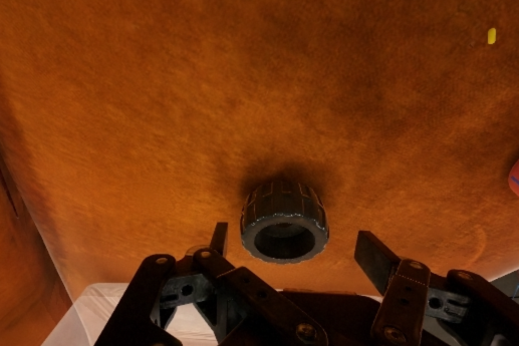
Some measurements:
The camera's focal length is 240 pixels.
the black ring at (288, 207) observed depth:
14.0 centimetres
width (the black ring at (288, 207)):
5.6 centimetres
